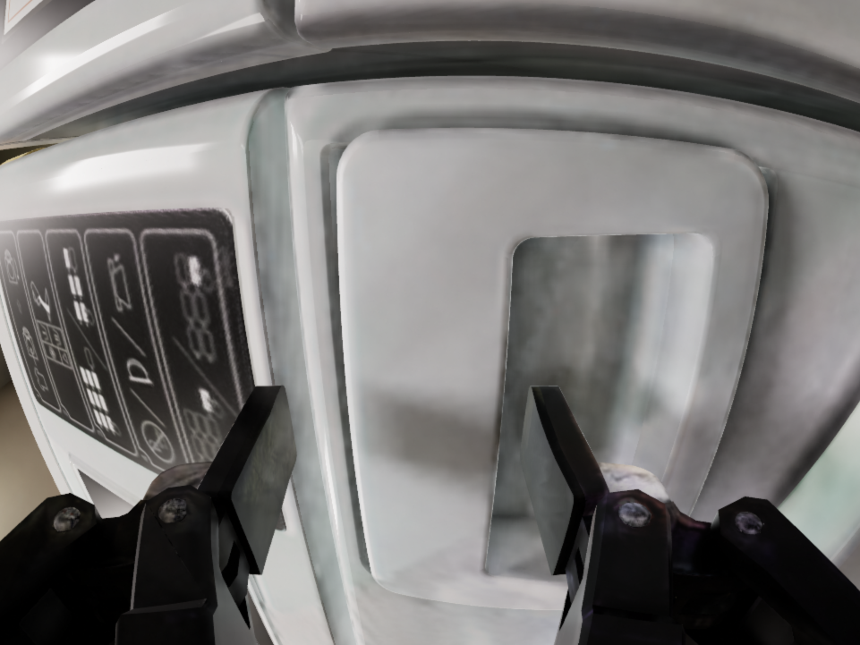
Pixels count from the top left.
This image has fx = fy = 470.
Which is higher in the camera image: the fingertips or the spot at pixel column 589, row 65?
In the camera image, the spot at pixel column 589, row 65 appears higher than the fingertips.

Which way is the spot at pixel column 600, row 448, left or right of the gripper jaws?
The spot at pixel column 600, row 448? right.

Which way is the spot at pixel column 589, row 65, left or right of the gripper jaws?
The spot at pixel column 589, row 65? right.

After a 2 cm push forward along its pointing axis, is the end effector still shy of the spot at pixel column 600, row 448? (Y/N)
N.

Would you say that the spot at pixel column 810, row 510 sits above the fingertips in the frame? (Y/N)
N.

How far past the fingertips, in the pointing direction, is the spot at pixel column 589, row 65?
Roughly 5.7 cm.

